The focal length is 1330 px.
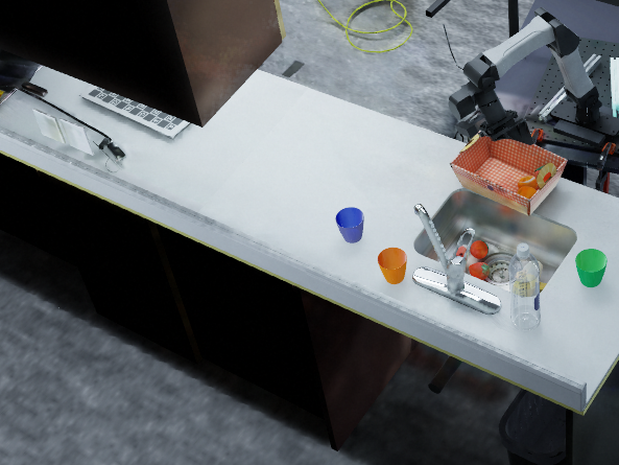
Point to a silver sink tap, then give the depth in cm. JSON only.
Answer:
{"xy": [431, 229], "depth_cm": 348.0}

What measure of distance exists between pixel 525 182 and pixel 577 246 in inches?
9.12

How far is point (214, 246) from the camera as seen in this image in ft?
12.194

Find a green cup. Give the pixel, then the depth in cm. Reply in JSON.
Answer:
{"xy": [594, 262], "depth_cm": 345.0}

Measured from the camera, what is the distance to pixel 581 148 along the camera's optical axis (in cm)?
382.2

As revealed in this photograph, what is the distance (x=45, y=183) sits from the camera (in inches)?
161.82

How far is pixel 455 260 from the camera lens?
3429mm

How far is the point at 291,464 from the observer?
4.236 metres

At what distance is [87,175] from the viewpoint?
152.51 inches

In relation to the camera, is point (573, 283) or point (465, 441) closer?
point (573, 283)

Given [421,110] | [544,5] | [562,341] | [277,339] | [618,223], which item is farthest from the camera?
[421,110]

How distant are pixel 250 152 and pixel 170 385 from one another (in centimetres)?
98.8

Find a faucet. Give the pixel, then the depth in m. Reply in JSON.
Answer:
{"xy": [426, 279], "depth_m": 3.516}

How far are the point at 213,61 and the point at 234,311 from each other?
101.5 cm

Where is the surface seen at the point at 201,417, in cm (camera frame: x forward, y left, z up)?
(440.1, 35.6, -61.3)

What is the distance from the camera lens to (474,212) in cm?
379.1

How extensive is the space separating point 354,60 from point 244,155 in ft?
5.345

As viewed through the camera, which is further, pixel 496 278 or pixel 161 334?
pixel 161 334

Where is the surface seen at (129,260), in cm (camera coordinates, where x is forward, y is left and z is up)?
(414.7, 56.2, -8.8)

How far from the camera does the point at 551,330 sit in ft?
11.062
